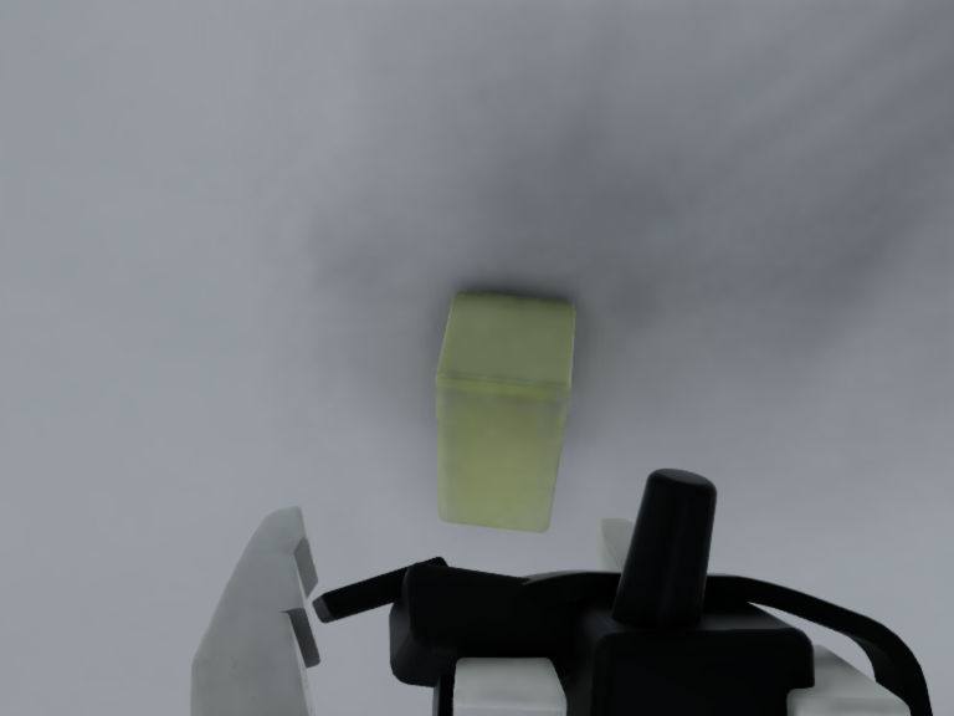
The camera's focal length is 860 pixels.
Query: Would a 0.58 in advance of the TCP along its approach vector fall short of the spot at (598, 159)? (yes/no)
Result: yes
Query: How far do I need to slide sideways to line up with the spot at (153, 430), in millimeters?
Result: Something like 71 mm to the left.
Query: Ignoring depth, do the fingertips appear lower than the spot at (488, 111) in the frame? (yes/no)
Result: Yes.
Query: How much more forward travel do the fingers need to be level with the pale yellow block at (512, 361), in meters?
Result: Still 0.021 m.
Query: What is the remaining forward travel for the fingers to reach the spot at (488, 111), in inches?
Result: About 1.3 in, forward only.
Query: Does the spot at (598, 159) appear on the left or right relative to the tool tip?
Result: Right, judging by the image.
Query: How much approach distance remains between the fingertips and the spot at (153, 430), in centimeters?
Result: Close to 4.9 cm.
